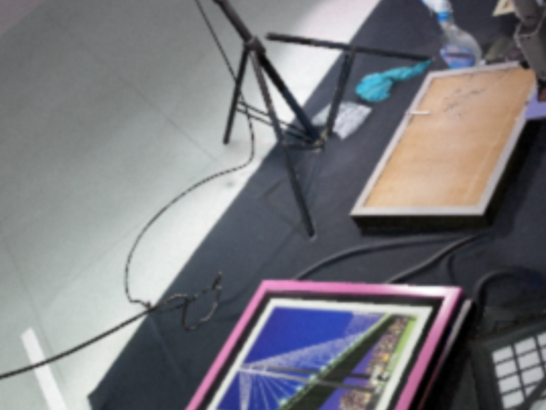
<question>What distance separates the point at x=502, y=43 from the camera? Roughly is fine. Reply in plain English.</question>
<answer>The z-distance from the camera to the point at x=502, y=43 is 2.0 m.</answer>
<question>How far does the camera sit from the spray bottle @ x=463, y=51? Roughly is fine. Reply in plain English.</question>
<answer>The distance between the camera and the spray bottle @ x=463, y=51 comes out to 1.9 m.</answer>
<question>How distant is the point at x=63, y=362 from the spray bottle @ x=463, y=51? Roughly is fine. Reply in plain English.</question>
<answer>Measured in 3D, the distance from the spray bottle @ x=463, y=51 to the point at x=63, y=362 is 1.1 m.</answer>
